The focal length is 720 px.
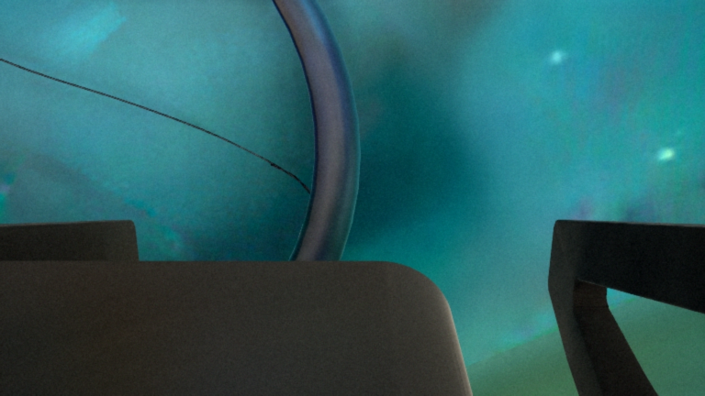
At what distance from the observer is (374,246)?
258mm

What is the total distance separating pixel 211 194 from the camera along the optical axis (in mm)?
250

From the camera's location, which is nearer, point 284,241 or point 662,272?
point 662,272

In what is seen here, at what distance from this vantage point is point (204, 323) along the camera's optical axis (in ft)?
0.16

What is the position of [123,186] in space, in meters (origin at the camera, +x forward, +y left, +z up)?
(0.248, 0.079, 0.004)

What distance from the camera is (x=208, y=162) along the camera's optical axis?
0.25m

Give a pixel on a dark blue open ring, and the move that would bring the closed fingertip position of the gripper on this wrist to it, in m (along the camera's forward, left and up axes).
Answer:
[317, 35], offset (0.059, 0.008, 0.055)

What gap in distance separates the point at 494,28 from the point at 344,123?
0.222 feet

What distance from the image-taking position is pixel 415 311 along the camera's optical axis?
0.05 m

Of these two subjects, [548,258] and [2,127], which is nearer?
[2,127]

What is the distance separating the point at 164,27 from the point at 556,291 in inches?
6.14

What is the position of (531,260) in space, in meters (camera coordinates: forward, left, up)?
(0.261, -0.065, -0.023)

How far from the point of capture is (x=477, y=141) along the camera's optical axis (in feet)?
0.80

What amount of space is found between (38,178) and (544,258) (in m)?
0.18

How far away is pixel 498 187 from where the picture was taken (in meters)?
0.25

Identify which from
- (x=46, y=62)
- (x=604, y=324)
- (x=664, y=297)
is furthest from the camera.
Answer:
(x=46, y=62)

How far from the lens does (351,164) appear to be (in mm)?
201

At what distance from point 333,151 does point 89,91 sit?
0.304 ft
